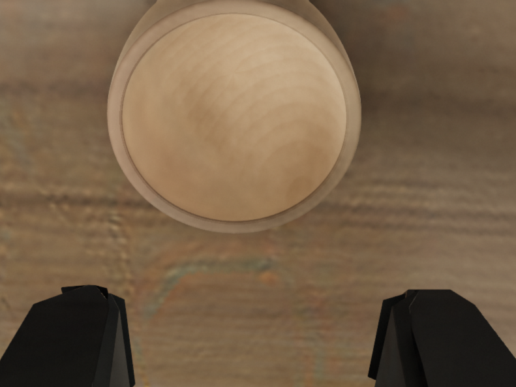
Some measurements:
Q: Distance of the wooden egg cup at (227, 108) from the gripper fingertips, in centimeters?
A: approximately 7.4 cm
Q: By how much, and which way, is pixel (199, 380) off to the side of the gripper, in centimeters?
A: left 1.2 cm
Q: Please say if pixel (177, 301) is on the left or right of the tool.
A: left
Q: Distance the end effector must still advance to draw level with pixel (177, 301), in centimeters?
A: approximately 8.5 cm
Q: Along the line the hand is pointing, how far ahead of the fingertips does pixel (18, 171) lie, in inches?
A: approximately 3.7 in
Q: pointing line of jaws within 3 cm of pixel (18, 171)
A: no
